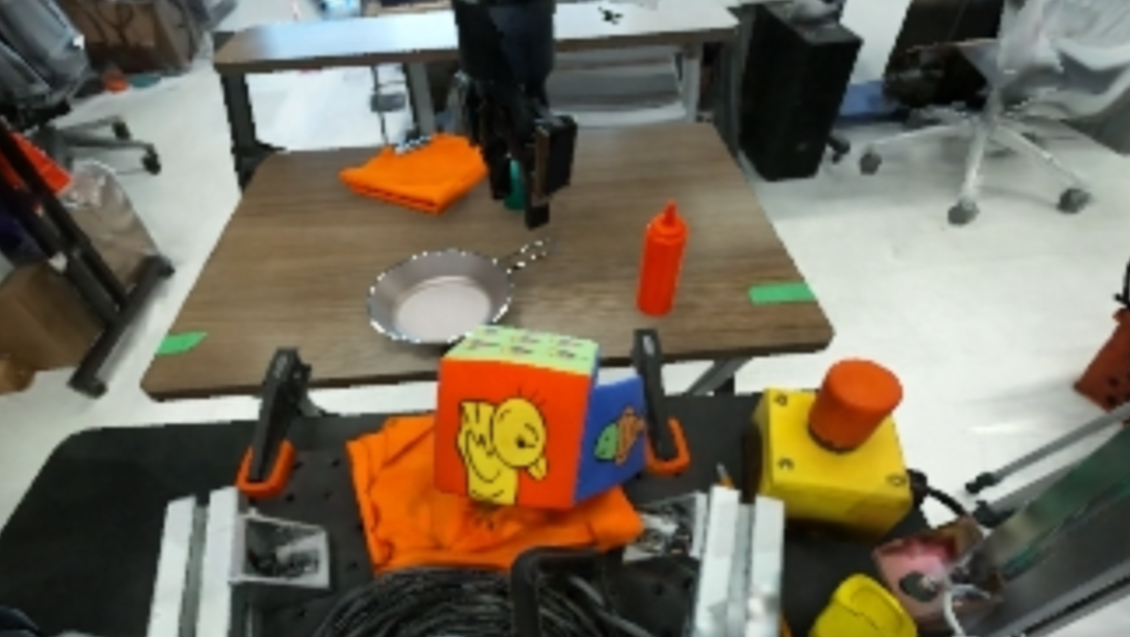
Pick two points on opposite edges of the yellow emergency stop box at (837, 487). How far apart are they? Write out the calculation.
Physical size ≈ 9.7 cm
Opposite edges: (811, 392), (853, 545)
Apparent size = √((853 − 811)² + (545 − 392)²) = 159 px
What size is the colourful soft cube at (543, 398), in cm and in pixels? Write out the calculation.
Physical size ≈ 9.4 cm
Opposite edges: (534, 507), (549, 336)
Apparent size = √((549 − 534)² + (507 − 336)²) = 172 px
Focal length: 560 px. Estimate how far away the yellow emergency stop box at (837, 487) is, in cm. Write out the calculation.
Depth = focal length × physical size ÷ apparent size = 560 × 9.7 ÷ 159 = 34.2 cm
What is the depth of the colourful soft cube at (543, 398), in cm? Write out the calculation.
Depth = focal length × physical size ÷ apparent size = 560 × 9.4 ÷ 172 = 30.6 cm
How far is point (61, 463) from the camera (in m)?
0.41
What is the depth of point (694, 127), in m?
0.78
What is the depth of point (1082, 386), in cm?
132.8
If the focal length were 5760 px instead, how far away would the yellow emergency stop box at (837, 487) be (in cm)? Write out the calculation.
Depth = focal length × physical size ÷ apparent size = 5760 × 9.7 ÷ 159 = 351.4 cm
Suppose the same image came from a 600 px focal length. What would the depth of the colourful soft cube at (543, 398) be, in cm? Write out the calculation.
Depth = focal length × physical size ÷ apparent size = 600 × 9.4 ÷ 172 = 32.8 cm
